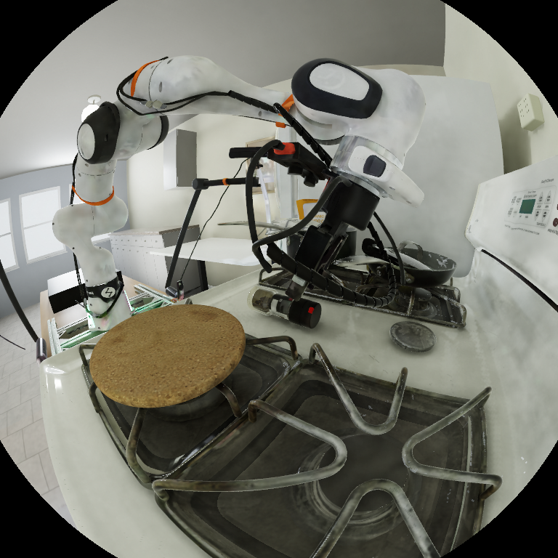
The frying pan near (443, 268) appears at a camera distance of 16 inches.
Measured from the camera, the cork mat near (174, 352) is 7 inches away.
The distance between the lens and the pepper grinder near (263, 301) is 14 inches.
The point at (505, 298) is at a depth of 9 inches.
